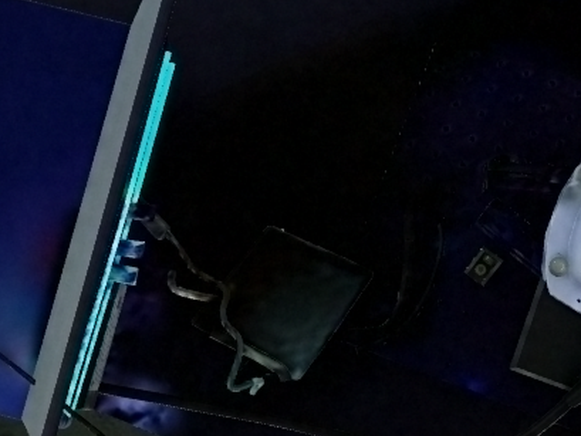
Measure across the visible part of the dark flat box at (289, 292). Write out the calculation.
Real span ~ 10.2 cm
Endpoints: (243, 258), (336, 328)
Apparent span = sqrt((336 - 243)**2 + (328 - 258)**2) = 116 px
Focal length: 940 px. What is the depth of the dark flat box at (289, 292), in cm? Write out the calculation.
Depth = focal length * real span / apparent span = 940 * 10.2 / 116 = 82.7 cm
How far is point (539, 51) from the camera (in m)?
0.882
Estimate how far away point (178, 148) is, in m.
0.871
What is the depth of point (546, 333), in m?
0.791
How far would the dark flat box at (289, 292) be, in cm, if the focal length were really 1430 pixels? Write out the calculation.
Depth = focal length * real span / apparent span = 1430 * 10.2 / 116 = 125.7 cm
